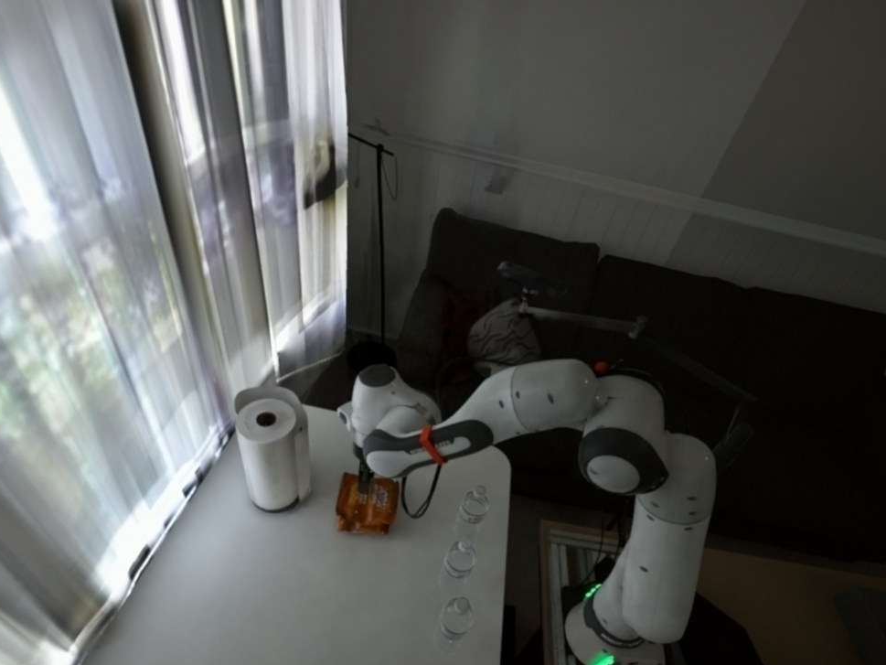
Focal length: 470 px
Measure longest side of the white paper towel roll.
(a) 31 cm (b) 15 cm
a

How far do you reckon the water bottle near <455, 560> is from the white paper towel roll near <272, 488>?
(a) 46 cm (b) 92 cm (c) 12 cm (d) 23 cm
a

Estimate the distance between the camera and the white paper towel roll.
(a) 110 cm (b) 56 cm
a

